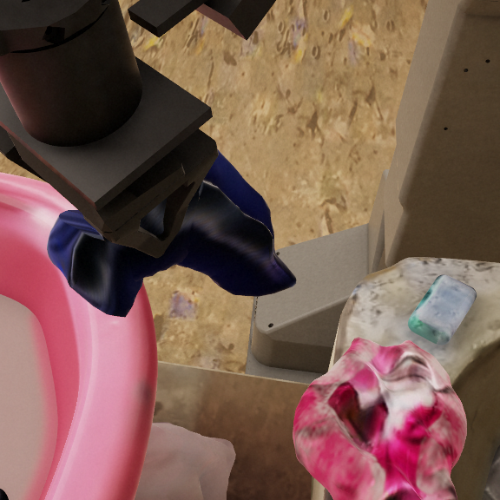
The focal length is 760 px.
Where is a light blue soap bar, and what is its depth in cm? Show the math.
Position in the image: (433, 307)
Edges: (423, 297), (461, 321)
Span in the image = sqrt((461 - 423)**2 + (321 - 297)**2) = 45 px
Physical span ~ 3.3 cm
Distance from the camera = focal length * physical span / span in the image = 760 * 3.3 / 45 = 55.7 cm
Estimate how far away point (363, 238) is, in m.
1.47
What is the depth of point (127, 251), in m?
0.40
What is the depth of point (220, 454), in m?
0.63
